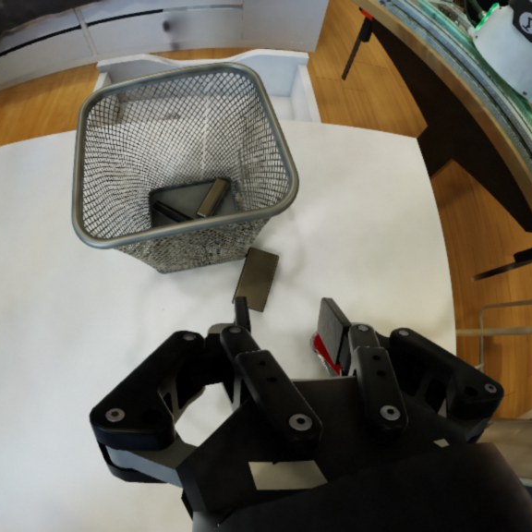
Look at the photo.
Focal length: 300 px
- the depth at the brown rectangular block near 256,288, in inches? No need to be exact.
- That's 8 inches.
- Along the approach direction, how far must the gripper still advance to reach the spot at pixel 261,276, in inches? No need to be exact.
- Approximately 2 inches.
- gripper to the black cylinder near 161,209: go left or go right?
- The black cylinder near 161,209? left.
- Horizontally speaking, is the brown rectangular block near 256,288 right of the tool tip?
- No.
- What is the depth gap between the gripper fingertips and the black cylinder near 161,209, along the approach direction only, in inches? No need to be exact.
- 3 inches ahead.
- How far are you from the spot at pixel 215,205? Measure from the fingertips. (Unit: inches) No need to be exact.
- It's 4 inches.
